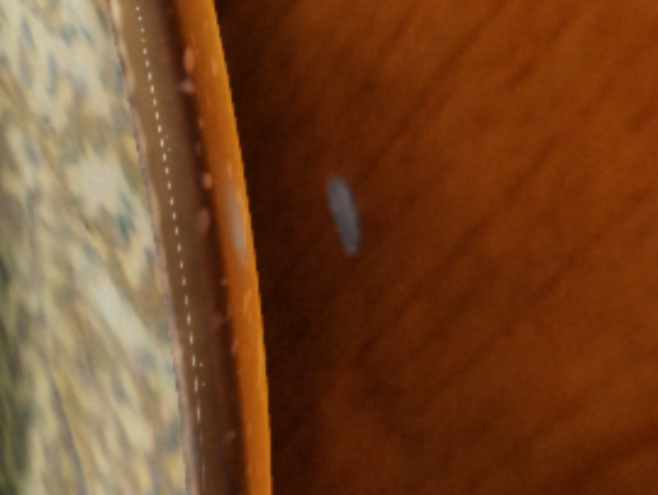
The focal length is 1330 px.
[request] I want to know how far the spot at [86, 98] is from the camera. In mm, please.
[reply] 110
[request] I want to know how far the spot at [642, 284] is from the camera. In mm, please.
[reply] 82
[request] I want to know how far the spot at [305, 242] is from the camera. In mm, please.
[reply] 107
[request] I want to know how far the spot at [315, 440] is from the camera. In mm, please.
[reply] 114
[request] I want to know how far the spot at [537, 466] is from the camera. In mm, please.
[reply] 94
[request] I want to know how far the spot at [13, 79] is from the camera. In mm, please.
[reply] 122
